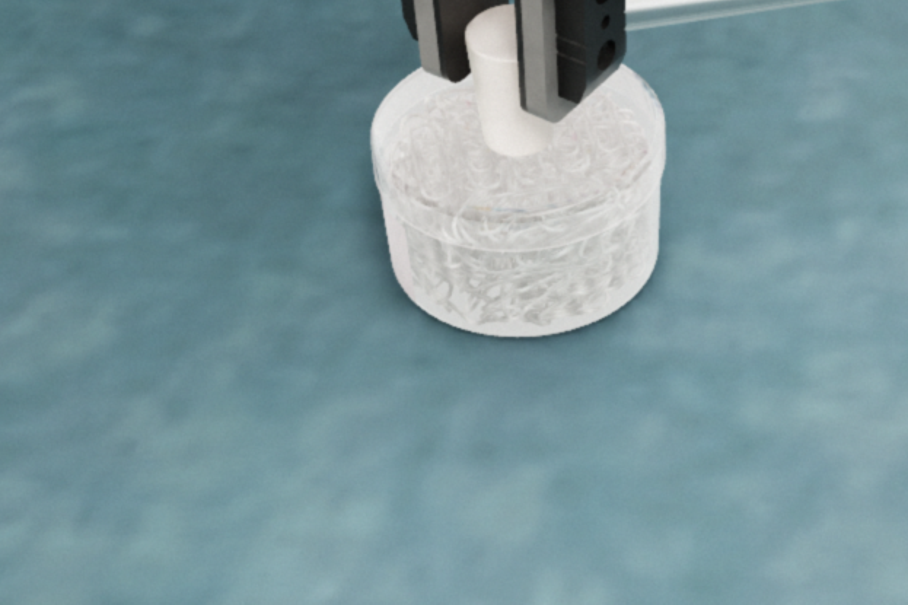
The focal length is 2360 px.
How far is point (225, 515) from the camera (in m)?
0.46
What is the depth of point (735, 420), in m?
0.48
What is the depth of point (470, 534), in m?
0.46
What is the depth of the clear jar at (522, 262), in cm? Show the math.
Physical size ≈ 5.6 cm
Edge pixels: (393, 269), (657, 255)
Size in the image = √((657 − 393)² + (269 − 255)²) = 264 px
Depth = focal length × physical size ÷ size in the image = 2360 × 5.6 ÷ 264 = 50.1 cm
